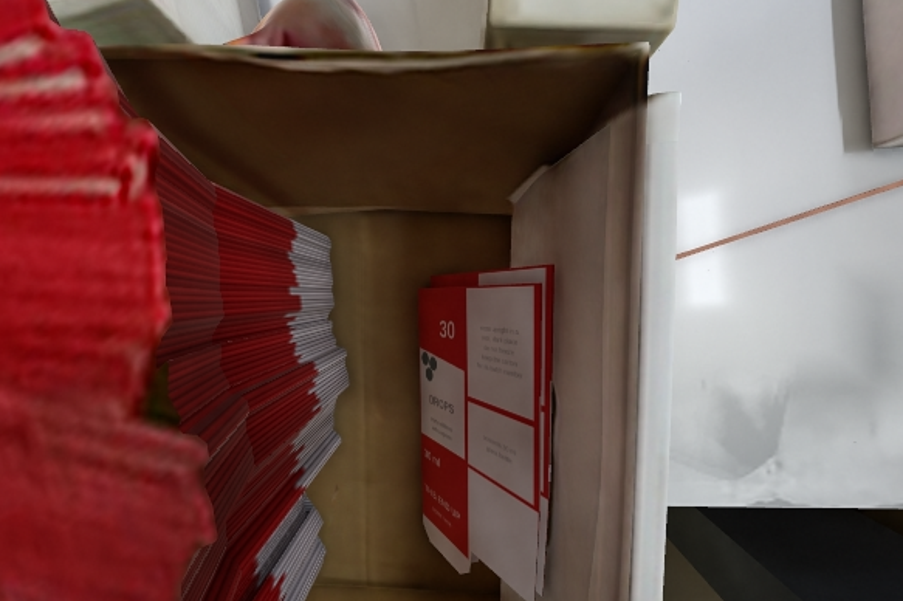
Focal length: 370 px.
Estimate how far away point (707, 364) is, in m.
0.25
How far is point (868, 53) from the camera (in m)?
0.23
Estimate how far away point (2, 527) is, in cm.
10.3
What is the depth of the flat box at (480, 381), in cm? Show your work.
Physical span ≈ 15.6 cm
Opposite edges: (480, 285), (480, 558)
Apparent span = 558 - 285 = 273 px
Distance from the camera = focal length · physical span / apparent span = 370 · 15.6 / 273 = 21.1 cm
